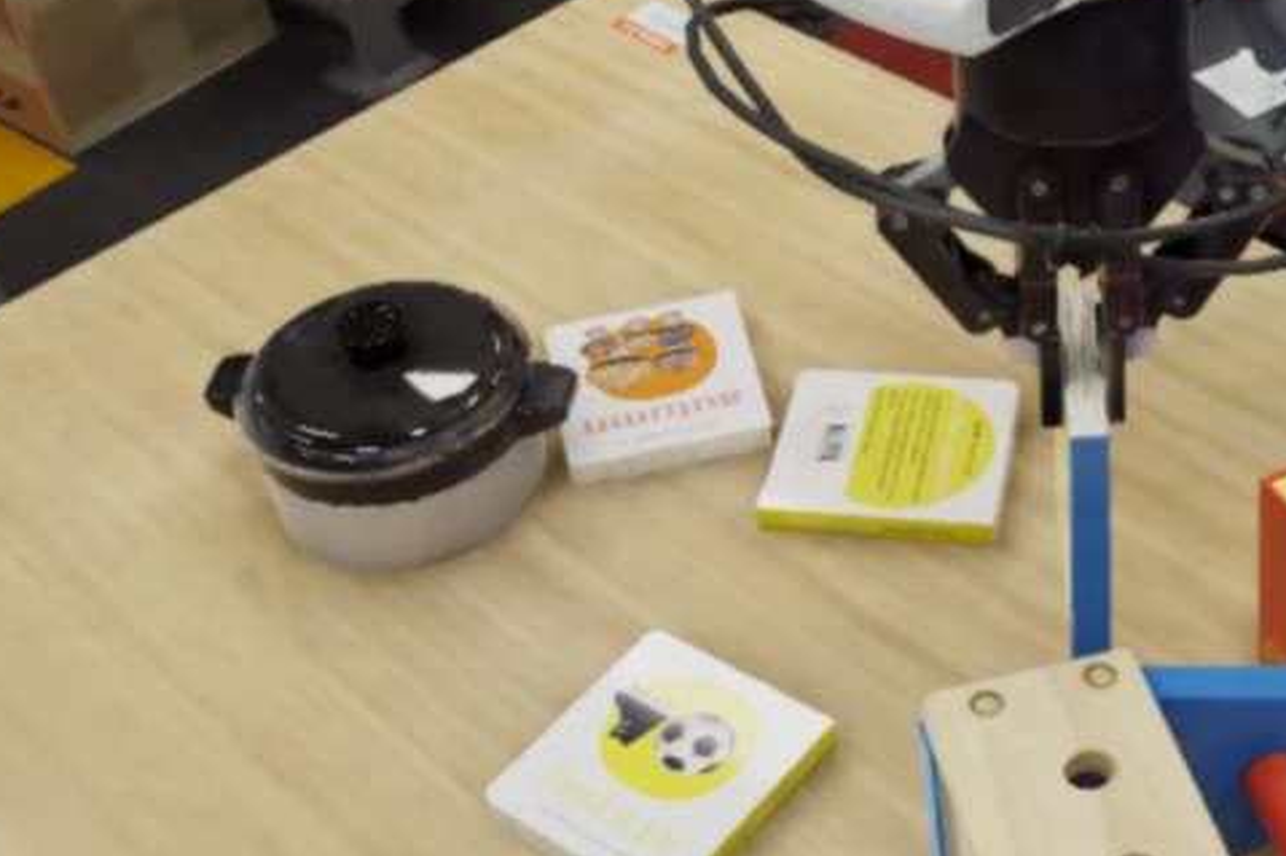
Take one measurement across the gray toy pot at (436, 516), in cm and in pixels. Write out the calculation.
Physical size ≈ 11.3 cm
Edge pixels: (287, 531), (544, 442)
Size in pixels = √((544 − 287)² + (531 − 442)²) = 272 px
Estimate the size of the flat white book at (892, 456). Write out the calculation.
Physical size ≈ 10.0 cm
Edge pixels: (776, 448), (1009, 464)
Size in pixels = √((1009 − 776)² + (464 − 448)²) = 234 px
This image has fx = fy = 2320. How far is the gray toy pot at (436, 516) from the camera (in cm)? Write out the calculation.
Depth = focal length × physical size ÷ size in pixels = 2320 × 11.3 ÷ 272 = 96.4 cm
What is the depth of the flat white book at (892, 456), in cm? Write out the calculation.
Depth = focal length × physical size ÷ size in pixels = 2320 × 10.0 ÷ 234 = 99.1 cm
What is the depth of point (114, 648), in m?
0.95
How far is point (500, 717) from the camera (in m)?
0.90
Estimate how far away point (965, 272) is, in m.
0.78
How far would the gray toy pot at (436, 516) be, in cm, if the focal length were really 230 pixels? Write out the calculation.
Depth = focal length × physical size ÷ size in pixels = 230 × 11.3 ÷ 272 = 9.6 cm
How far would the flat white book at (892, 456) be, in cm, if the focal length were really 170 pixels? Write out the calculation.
Depth = focal length × physical size ÷ size in pixels = 170 × 10.0 ÷ 234 = 7.3 cm
